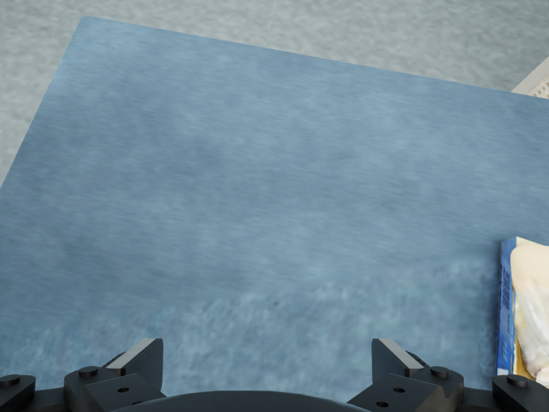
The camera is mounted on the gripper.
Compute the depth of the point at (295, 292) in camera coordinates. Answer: 13.1 inches.
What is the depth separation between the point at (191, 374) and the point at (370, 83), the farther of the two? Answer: 3.5 inches.
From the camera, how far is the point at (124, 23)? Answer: 16.7 inches.
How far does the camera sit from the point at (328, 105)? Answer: 15.5 inches.
